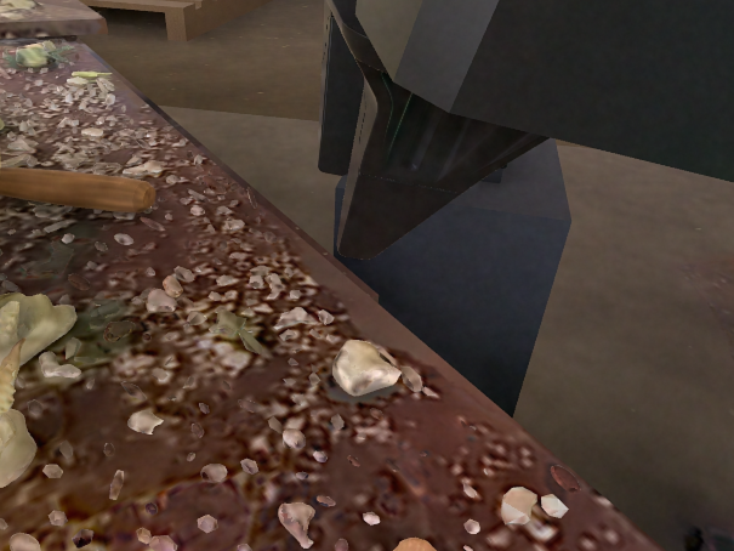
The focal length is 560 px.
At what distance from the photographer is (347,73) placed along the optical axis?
0.587ft

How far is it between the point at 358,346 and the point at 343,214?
66 mm

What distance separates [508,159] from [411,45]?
3.02 inches

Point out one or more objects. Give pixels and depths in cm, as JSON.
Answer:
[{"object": "leaf scrap", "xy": [37, 55], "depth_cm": 52.2}]

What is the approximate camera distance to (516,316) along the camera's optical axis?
1.218 feet

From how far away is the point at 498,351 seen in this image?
15.36 inches

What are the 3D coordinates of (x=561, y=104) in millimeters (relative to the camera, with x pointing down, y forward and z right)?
(-20, 66, 22)

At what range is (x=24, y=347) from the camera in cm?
20.6

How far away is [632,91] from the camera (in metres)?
0.066

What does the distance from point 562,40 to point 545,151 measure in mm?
376

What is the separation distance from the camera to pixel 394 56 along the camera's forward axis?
0.217 feet

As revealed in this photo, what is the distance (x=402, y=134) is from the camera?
12.9 cm

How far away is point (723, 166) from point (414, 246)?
0.924 feet

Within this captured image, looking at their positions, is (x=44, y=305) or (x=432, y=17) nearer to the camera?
(x=432, y=17)

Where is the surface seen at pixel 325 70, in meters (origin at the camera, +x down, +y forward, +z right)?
(-0.065, 0.178, -0.013)

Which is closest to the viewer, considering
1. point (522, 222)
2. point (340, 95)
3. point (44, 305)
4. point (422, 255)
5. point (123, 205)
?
point (340, 95)

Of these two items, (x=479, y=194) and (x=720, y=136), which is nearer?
(x=720, y=136)

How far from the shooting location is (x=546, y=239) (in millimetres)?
337
